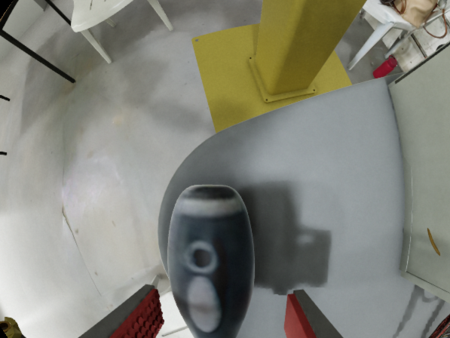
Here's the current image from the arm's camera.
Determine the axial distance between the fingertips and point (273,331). 26 millimeters
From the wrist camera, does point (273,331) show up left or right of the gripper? Right
